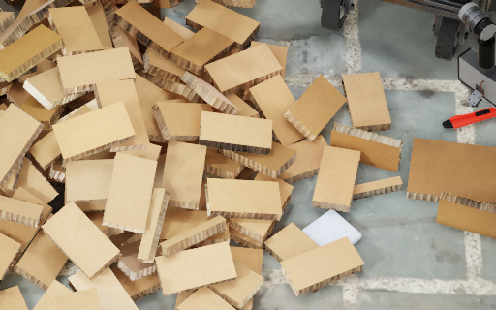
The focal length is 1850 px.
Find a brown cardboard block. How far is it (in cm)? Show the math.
Pixel: (332, 195)
Endpoints: (317, 175), (355, 182)
Size in pixels = √((355 - 317)² + (182 - 175)²) = 39 px
Actual size ≈ 9.6 cm
Distance from the camera = focal length · actual size / size in pixels = 1850 · 9.6 / 39 = 455.4 cm
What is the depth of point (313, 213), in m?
4.616
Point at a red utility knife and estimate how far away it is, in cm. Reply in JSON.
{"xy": [477, 117], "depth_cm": 480.3}
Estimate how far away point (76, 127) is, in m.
4.449
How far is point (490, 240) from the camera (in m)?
4.569
